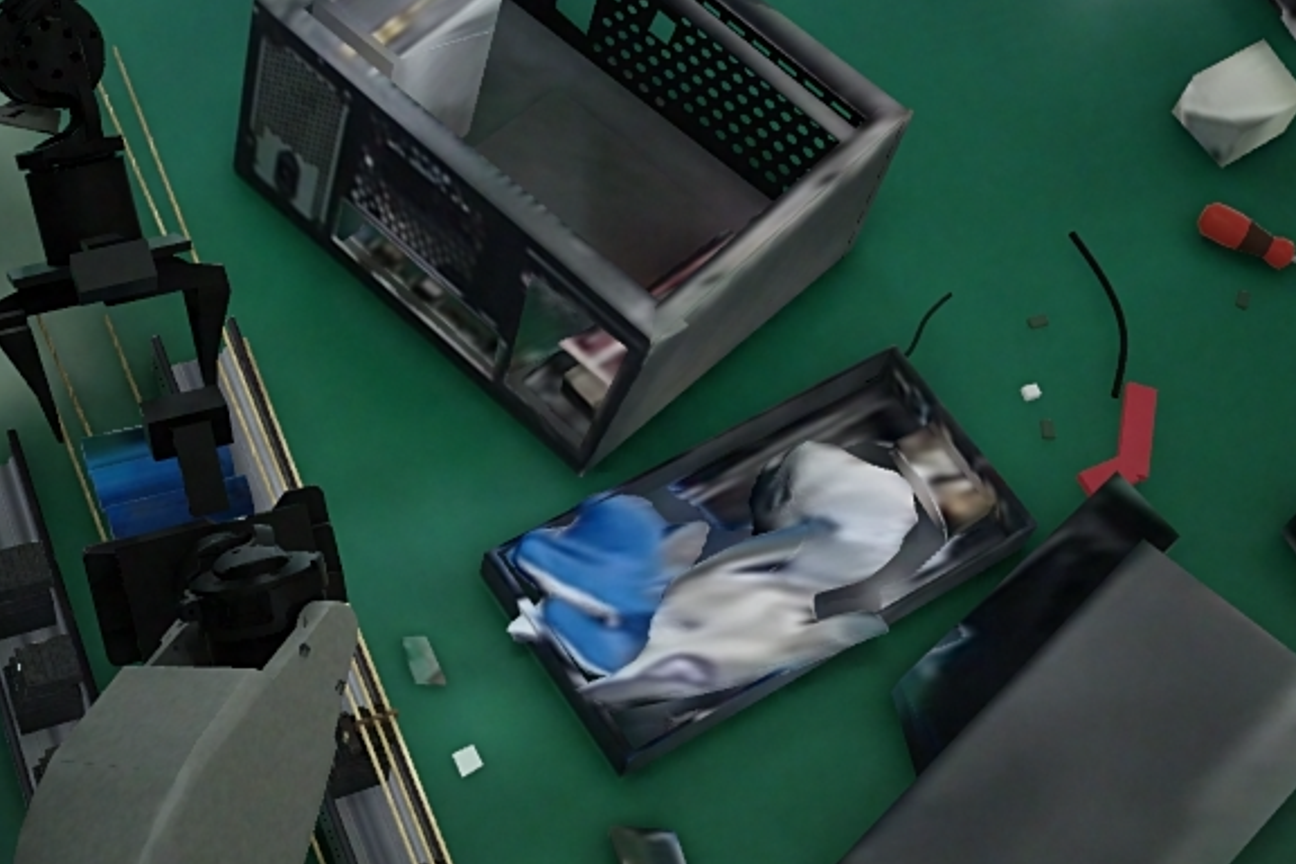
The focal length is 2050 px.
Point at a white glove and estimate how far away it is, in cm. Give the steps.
Location: (851, 534)
Endpoints: (754, 488), (895, 553)
Apparent size = sqrt((895 - 754)**2 + (553 - 488)**2) = 155 px
True size ~ 10.5 cm
Depth = focal length * true size / apparent size = 2050 * 10.5 / 155 = 138.9 cm
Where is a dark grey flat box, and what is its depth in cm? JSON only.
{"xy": [1105, 723], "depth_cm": 131.7}
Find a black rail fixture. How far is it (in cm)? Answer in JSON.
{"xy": [30, 685], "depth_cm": 120.2}
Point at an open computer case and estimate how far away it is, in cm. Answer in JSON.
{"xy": [451, 199], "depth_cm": 132.9}
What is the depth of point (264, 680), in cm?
90.6
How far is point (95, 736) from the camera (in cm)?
91.2
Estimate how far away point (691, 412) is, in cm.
144.8
